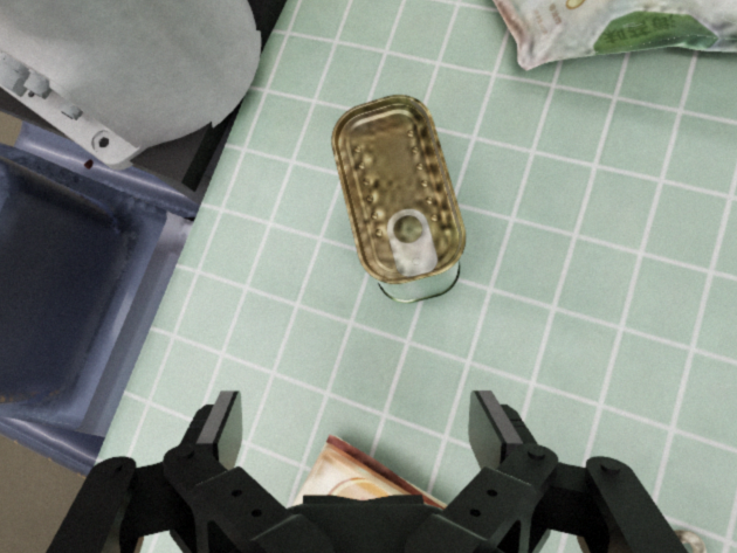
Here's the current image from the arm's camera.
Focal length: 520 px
sensor-to-point at (29, 265) distance - 419mm
range to the point at (77, 274) - 476mm
the point at (388, 153) distance to camera - 271mm
distance from the point at (532, 498) to the point at (29, 265) - 435mm
deeper of the point at (73, 133) and the point at (532, 498) - the point at (73, 133)
the point at (257, 28) z distance from camera - 365mm
